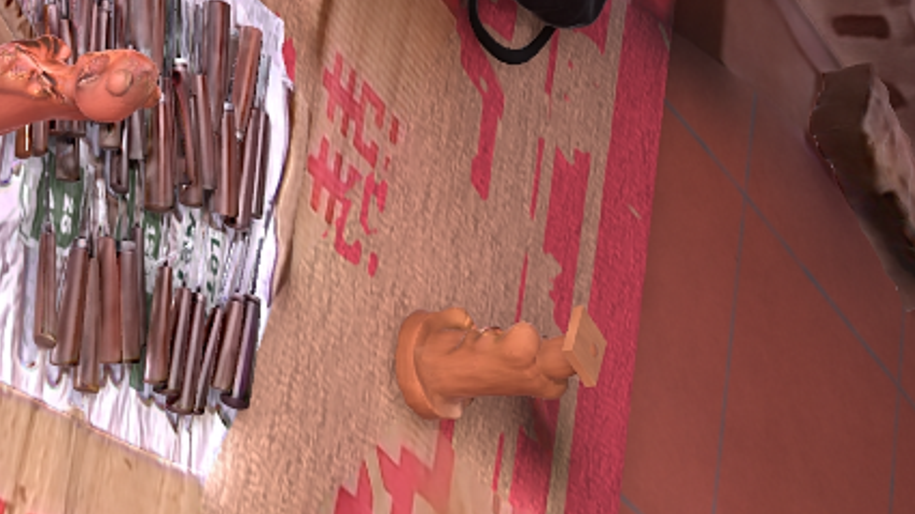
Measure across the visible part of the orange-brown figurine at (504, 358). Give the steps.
Real size ≈ 19.6 cm
Endpoints: (396, 366), (604, 352)
Apparent size = √((604 − 396)² + (366 − 352)²) = 208 px
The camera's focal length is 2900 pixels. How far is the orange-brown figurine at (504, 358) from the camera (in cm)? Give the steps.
Distance from the camera = focal length × real size / apparent size = 2900 × 19.6 / 208 = 273.3 cm
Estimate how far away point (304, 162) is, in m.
2.63
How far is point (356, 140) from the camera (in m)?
2.77
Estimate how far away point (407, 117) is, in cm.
285.3
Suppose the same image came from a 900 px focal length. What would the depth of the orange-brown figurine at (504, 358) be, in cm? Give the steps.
Distance from the camera = focal length × real size / apparent size = 900 × 19.6 / 208 = 84.8 cm
